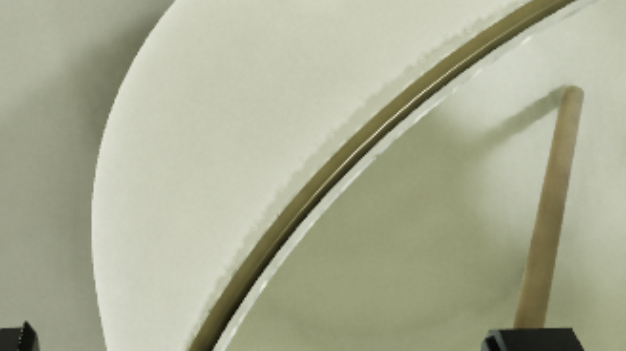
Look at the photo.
Input: What's the distance to the wooden chopstick at (x=541, y=241) from the camera position?
Output: Approx. 13.8 centimetres
Input: Depth check: is the point at (x=165, y=159) in front of the point at (x=460, y=140) from the camera's point of view? Return a boolean.
Output: True
Input: Please compute the straight-line distance between the wooden chopstick at (x=541, y=241) and the point at (x=98, y=174).
Output: Approx. 5.1 centimetres
Input: the point at (x=98, y=174) or the point at (x=604, y=10) nearer to camera
Output: The point at (x=98, y=174)
